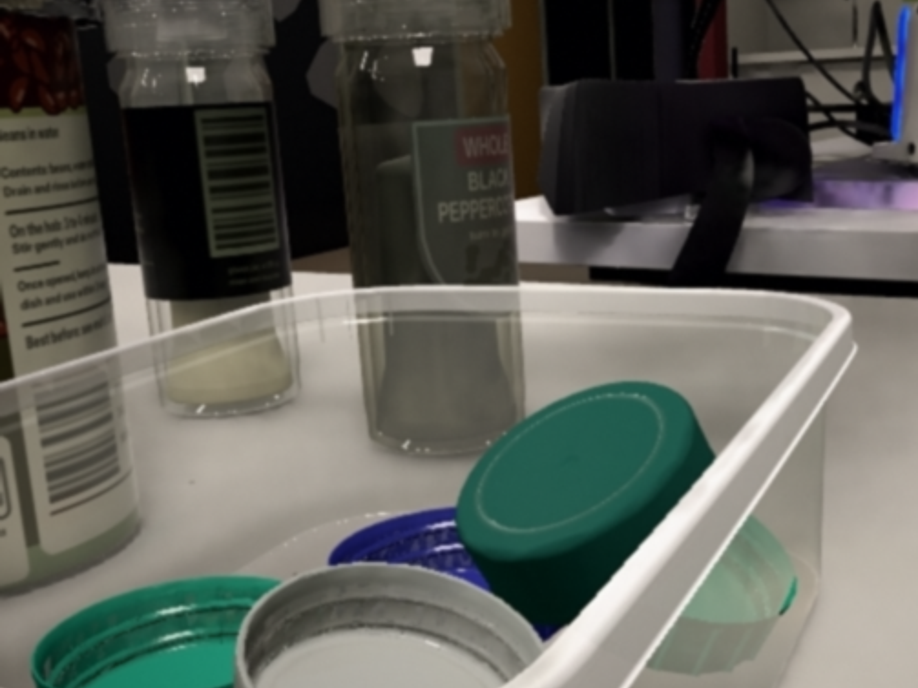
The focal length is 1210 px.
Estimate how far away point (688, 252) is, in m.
0.59
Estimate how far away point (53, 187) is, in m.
0.23
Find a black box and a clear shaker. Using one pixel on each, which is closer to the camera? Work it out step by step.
Black box: pixel (681, 156), depth ≈ 62.4 cm
Clear shaker: pixel (199, 221), depth ≈ 34.2 cm
Depths: 34.2 < 62.4
Closer: clear shaker
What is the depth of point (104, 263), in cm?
25.3
